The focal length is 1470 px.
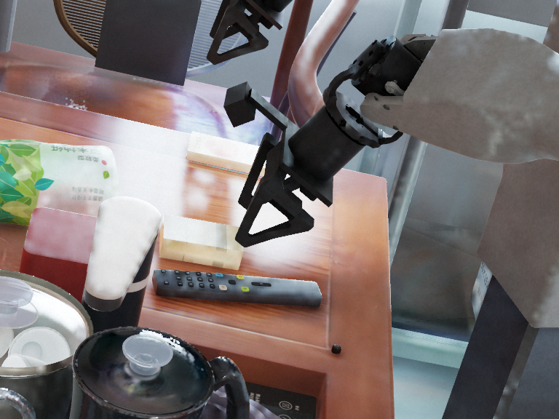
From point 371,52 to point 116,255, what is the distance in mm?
324

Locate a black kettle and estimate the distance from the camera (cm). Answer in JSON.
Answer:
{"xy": [239, 406], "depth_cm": 125.6}

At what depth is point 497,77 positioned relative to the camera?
1.305 metres

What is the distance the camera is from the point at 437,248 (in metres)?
2.930

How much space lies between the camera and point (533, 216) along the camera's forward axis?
1707 mm

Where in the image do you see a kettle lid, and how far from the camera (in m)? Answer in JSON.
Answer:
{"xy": [142, 362], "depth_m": 1.177}

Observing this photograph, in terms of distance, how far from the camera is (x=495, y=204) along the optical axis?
5.865 feet

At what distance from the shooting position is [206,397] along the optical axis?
1.192 meters

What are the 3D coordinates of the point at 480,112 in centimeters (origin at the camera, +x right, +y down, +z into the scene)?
(17.8, -8.6, 130.2)

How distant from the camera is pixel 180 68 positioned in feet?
8.422

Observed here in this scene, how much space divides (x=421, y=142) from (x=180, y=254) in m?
0.923

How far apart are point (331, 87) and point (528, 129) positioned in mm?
207

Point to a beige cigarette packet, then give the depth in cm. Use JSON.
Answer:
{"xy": [219, 243], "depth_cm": 158.7}

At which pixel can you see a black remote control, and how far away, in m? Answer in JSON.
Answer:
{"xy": [177, 288], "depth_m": 1.513}

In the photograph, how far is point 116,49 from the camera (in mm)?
2552

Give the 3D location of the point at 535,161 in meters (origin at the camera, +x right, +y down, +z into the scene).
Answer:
(0.296, -0.056, 1.706)

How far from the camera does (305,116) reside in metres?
2.093

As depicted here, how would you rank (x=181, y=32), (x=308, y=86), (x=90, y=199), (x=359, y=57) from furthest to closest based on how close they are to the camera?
(x=181, y=32) → (x=308, y=86) → (x=90, y=199) → (x=359, y=57)

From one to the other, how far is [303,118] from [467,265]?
899 mm

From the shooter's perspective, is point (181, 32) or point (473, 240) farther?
point (473, 240)

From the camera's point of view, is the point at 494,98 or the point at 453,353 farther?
the point at 453,353
